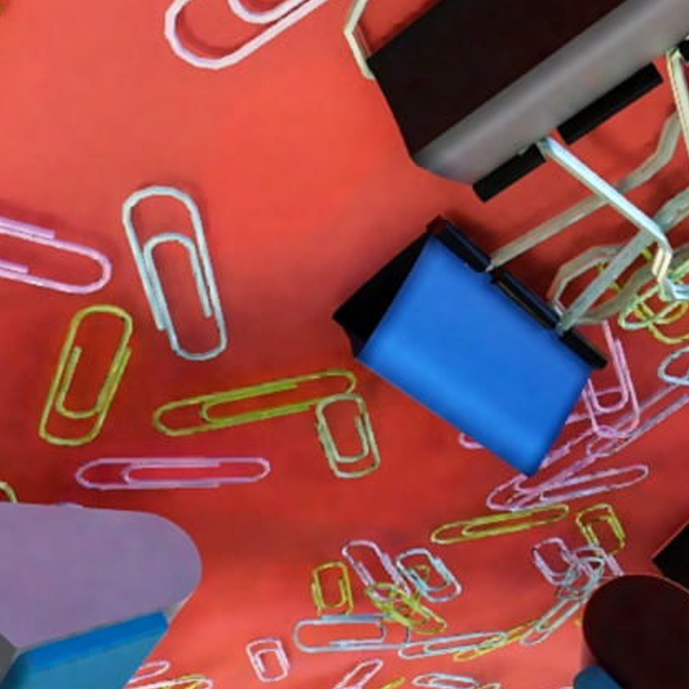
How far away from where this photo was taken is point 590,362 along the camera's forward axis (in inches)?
4.17

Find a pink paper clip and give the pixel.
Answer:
[200,463]

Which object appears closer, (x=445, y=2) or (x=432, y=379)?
(x=445, y=2)

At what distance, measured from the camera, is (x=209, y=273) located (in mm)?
94

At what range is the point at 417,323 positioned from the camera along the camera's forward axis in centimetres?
9.5

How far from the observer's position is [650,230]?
0.09m

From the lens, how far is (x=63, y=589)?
0.326 ft

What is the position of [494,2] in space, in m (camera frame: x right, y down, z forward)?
(0.012, -0.028, 0.070)

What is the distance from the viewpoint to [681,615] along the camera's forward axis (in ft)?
0.33

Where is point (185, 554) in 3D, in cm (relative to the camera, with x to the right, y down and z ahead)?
(-2.0, 2.7, 11.2)

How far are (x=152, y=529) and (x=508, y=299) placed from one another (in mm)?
54

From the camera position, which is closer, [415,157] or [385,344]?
[415,157]

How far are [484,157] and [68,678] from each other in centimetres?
7.4

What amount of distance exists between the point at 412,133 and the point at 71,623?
0.07 m

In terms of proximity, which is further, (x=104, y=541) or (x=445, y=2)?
(x=104, y=541)

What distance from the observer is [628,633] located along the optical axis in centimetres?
10.0

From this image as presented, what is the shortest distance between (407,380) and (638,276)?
1.32 inches

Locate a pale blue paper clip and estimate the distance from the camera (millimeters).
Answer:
(205, 266), 93 millimeters

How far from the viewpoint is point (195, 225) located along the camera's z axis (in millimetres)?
89
